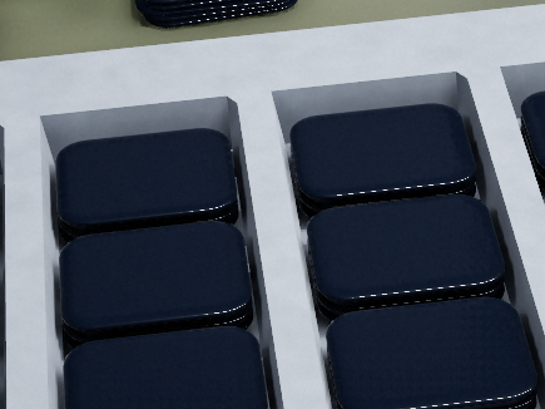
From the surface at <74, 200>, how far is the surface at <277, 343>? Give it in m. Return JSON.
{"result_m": 0.085}
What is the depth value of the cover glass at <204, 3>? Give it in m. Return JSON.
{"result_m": 0.674}
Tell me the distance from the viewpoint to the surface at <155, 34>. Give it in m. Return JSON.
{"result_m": 0.673}
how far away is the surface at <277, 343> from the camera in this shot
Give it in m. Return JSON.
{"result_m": 0.536}
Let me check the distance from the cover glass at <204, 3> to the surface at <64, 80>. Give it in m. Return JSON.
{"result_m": 0.062}
